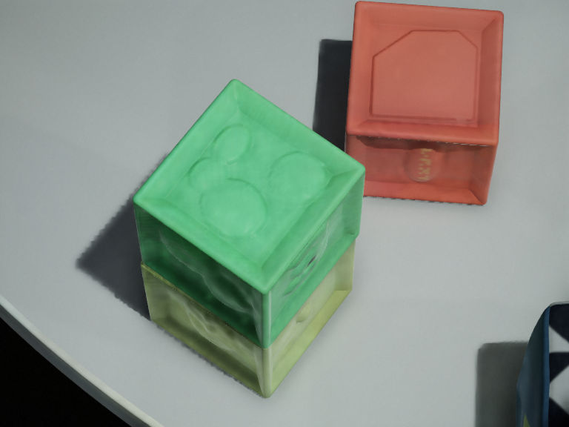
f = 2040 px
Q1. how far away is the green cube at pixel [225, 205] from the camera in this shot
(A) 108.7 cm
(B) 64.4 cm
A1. B

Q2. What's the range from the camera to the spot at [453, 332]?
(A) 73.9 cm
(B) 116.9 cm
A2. A

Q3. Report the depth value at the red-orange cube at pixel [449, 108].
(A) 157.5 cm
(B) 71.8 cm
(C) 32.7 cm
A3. B

